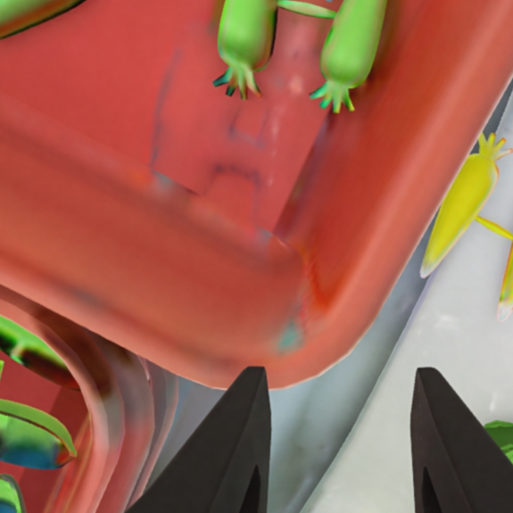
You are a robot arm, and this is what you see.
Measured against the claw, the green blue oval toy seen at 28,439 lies left.
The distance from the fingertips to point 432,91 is 2.5 inches.
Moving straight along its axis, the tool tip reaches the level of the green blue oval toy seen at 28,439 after 1.3 inches.
